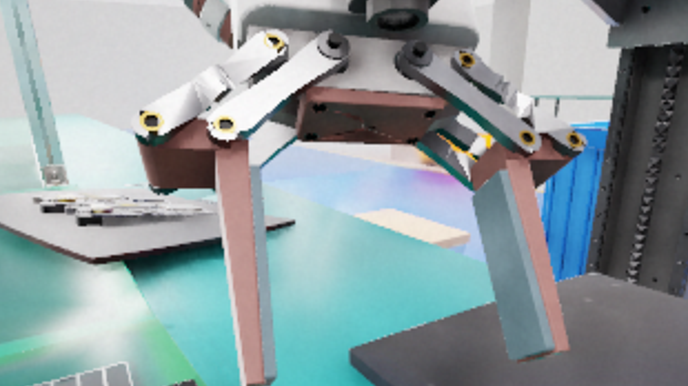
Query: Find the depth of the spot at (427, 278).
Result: 0.417 m
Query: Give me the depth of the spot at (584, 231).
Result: 1.111 m
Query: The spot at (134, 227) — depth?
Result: 0.526 m
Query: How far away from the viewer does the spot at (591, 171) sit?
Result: 1.095 m
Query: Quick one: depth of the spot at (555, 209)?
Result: 1.182 m
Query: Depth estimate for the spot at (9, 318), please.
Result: 0.321 m
